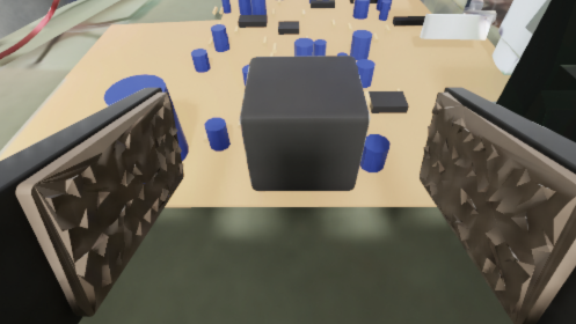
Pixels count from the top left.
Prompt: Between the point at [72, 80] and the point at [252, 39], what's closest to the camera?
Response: The point at [72, 80] is closer to the camera.

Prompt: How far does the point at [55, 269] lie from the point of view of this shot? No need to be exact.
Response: 4 centimetres, roughly.

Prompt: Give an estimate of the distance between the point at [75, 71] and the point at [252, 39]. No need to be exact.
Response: 12 centimetres or so.

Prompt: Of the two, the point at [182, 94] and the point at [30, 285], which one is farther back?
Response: The point at [182, 94].

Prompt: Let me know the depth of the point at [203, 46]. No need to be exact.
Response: Looks like 22 centimetres.

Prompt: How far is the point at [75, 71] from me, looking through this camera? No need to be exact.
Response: Close to 20 centimetres.

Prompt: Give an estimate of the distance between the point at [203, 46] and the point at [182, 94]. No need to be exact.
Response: It comes to 6 centimetres.

